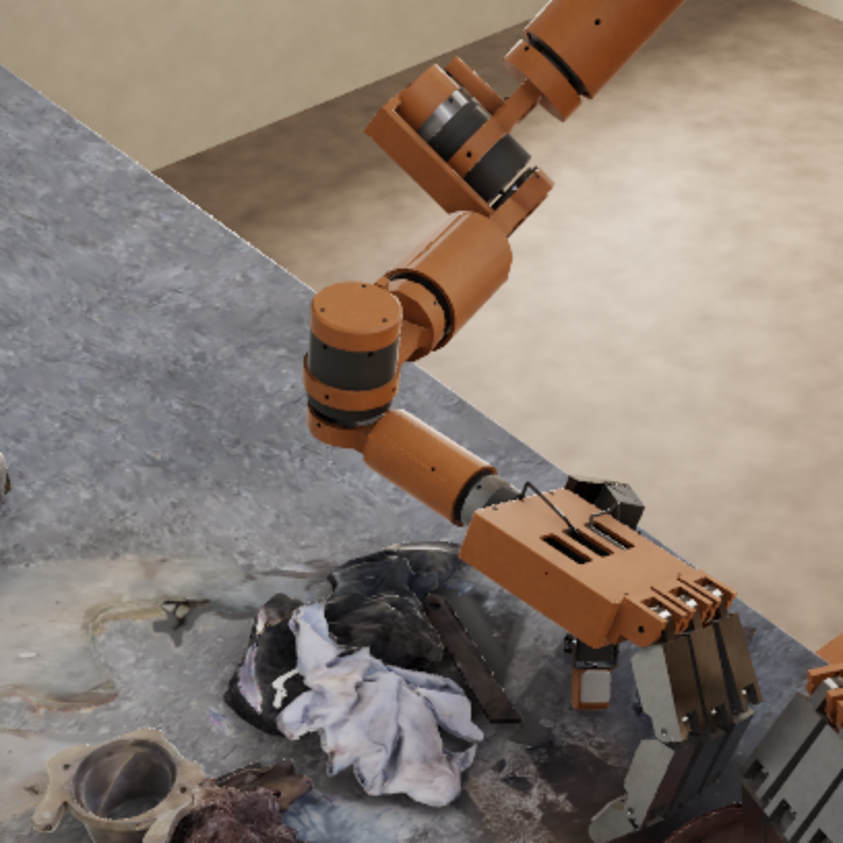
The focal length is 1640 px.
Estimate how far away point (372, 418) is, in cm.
122.2
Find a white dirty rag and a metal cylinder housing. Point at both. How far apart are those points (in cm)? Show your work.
White dirty rag: at (389, 728), depth ≈ 119.8 cm
Metal cylinder housing: at (98, 786), depth ≈ 119.5 cm
Gap across the image ≈ 21.6 cm
Depth gap = 119.8 - 119.5 = 0.3 cm
Distance = √(gap across the image² + depth gap²) = √(21.6² + 0.3²) = 21.6 cm
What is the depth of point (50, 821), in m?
1.140
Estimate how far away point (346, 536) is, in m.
1.420
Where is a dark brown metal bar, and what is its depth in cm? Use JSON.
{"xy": [461, 651], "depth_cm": 130.3}
